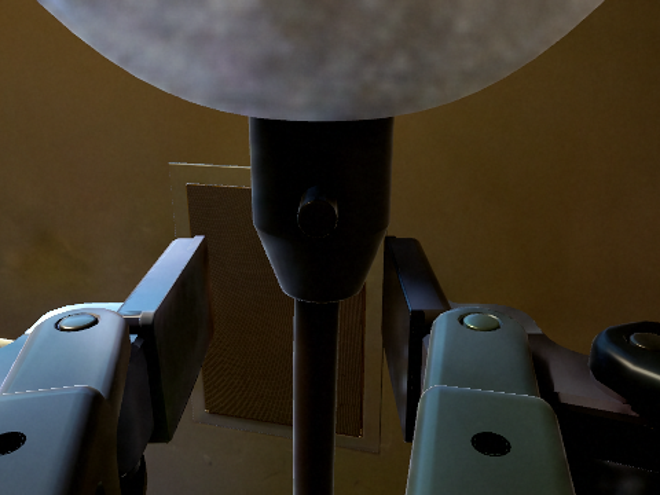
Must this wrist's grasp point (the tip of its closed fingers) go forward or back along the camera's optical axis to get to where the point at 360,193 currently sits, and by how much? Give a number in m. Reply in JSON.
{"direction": "forward", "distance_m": 0.054}

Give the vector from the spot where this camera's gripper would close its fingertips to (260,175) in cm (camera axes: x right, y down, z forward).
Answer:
(-1.4, -2.9, 5.8)

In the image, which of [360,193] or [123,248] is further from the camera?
[123,248]

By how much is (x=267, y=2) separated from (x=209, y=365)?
0.710 metres

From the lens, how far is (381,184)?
0.181 m

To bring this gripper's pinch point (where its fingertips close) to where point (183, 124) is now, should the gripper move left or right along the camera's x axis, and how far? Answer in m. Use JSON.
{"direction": "left", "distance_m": 0.159}

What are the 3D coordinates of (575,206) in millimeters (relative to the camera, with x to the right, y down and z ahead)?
(244, -40, 590)

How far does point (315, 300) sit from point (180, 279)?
0.326ft

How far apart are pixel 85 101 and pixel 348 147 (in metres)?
0.615

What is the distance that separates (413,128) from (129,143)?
0.333 metres

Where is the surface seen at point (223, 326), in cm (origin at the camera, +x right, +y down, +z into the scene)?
(-13.5, 10.0, 74.7)

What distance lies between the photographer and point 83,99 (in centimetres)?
69.2

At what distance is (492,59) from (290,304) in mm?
593

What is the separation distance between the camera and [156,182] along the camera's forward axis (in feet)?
2.310

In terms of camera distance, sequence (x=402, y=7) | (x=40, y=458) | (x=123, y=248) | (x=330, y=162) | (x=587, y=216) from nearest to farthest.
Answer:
(x=40, y=458)
(x=402, y=7)
(x=330, y=162)
(x=587, y=216)
(x=123, y=248)

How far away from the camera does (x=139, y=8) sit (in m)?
0.116

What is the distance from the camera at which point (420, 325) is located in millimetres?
82

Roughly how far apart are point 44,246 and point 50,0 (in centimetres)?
72.0

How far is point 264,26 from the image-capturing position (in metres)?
0.113

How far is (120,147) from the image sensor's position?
27.58 inches

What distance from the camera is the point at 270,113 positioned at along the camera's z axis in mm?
151

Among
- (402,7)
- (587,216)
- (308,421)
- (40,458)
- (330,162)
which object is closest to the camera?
(40,458)

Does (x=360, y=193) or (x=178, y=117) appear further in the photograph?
(x=178, y=117)

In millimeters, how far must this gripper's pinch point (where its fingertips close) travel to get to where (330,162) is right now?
58

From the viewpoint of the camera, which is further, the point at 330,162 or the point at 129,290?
the point at 129,290

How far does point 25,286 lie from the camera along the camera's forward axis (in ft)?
2.659

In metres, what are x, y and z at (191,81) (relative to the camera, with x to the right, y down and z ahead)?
(-0.032, -0.039, 0.138)
